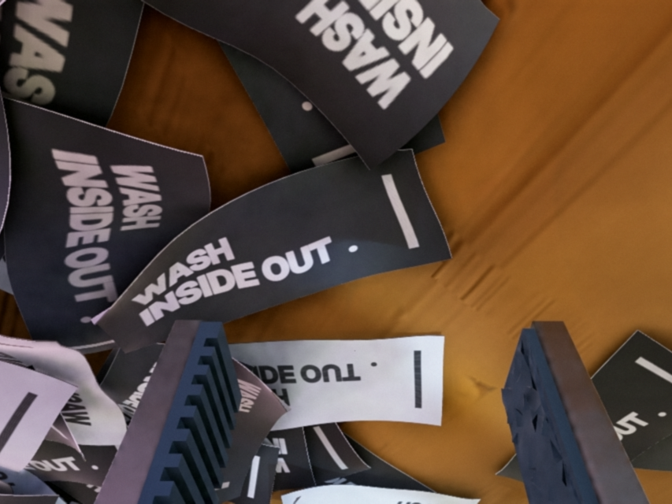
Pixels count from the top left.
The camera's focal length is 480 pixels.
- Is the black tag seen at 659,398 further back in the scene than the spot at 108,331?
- Yes.
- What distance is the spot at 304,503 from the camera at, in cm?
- Roughly 19.8cm.
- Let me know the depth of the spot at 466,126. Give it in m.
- Roughly 0.116m.
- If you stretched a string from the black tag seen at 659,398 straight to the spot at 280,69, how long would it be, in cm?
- Roughly 15.7cm.
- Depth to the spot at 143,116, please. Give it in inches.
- Roughly 4.7in.
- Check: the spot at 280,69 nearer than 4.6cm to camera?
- No.
